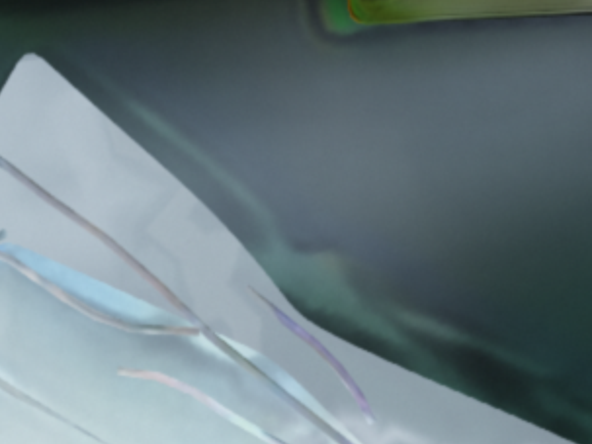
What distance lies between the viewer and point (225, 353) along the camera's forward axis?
8.57 inches

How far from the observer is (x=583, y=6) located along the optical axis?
25.1 cm

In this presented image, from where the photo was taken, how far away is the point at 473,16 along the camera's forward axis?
250mm

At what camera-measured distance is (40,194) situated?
0.737ft

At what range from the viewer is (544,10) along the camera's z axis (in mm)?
251

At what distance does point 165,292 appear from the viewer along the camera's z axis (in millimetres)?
220

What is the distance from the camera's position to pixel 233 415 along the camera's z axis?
0.696 ft
